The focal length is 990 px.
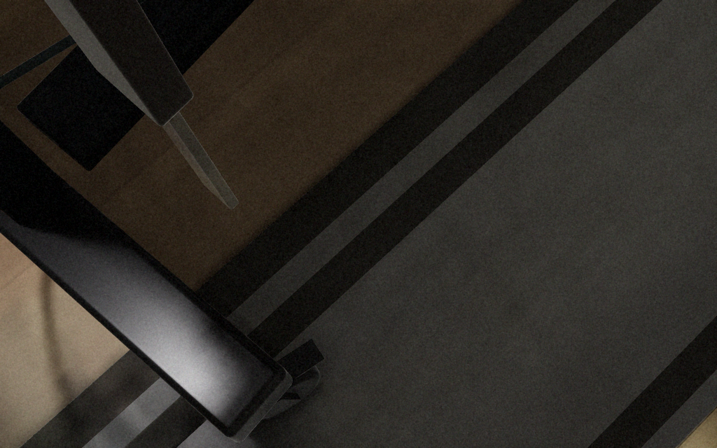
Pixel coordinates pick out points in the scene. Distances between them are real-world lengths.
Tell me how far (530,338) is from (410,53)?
307 millimetres

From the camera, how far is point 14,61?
1013 mm

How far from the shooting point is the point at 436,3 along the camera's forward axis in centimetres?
99.0

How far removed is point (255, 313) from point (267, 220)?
92mm

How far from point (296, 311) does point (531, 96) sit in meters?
0.299

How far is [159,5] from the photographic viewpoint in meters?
0.860

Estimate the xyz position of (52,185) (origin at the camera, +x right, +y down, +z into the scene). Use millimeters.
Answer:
(-248, -32, 805)

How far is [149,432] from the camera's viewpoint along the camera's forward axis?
0.856m

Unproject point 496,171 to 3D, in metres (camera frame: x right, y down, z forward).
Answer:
(0.127, -0.048, 0.912)

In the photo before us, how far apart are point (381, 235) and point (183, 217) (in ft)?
0.621

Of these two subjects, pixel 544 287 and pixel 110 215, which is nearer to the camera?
pixel 544 287

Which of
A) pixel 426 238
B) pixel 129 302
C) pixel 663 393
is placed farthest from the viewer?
pixel 426 238

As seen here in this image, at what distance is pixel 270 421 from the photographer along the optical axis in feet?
2.789

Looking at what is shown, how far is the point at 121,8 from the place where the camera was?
0.278 meters

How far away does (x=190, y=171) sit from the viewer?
95.0 centimetres

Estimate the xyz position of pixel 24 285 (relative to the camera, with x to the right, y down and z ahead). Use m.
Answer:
(-0.311, 0.057, 0.924)

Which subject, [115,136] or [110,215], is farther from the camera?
[110,215]

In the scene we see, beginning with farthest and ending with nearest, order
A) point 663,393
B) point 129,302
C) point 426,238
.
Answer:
point 426,238
point 663,393
point 129,302

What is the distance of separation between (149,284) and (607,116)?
445mm

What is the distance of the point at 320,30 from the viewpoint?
992 millimetres

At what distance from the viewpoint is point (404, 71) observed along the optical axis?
0.966 m

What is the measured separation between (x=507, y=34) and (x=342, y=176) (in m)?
0.215

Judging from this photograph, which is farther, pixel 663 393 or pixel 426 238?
pixel 426 238
